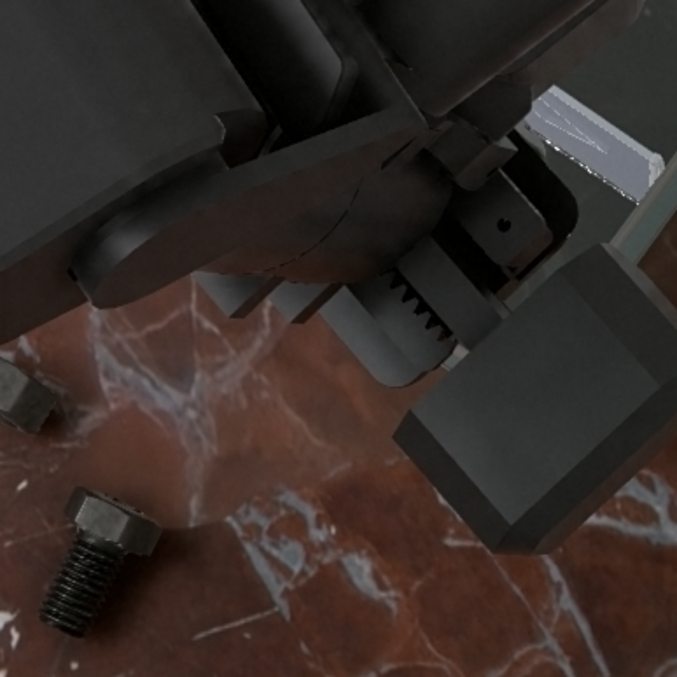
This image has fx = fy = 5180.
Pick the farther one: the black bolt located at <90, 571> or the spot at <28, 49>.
the black bolt located at <90, 571>
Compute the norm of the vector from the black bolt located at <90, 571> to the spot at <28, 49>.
1.0 ft
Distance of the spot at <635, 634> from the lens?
4.0 ft
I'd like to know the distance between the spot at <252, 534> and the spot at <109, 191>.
1.1 ft
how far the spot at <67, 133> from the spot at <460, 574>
1.1 ft
